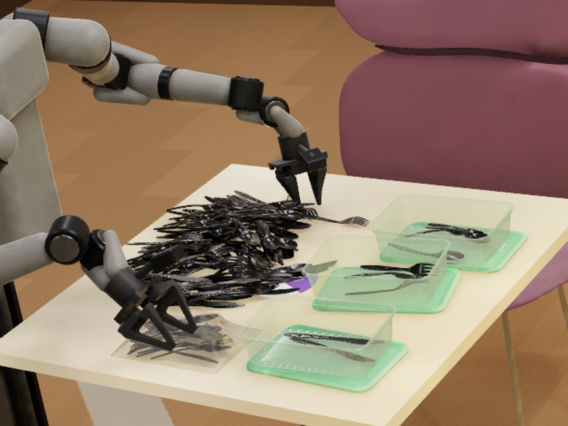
Question: is the black utensil at pixel x=257, y=273 further away than 4.9m from cam
Yes or no?
Answer: no

Question: Which object has the greater depth, the spot at x=264, y=222 or the black knife at pixel x=342, y=339? Answer in a sentence.
Answer: Seen from the camera, of the spot at x=264, y=222 and the black knife at pixel x=342, y=339 the further one is the spot at x=264, y=222.

Question: Tell me the distance from the viewpoint to the spot at x=547, y=138. Answer in a sentence.
Answer: In this image, the depth of the spot at x=547, y=138 is roughly 3.71m.

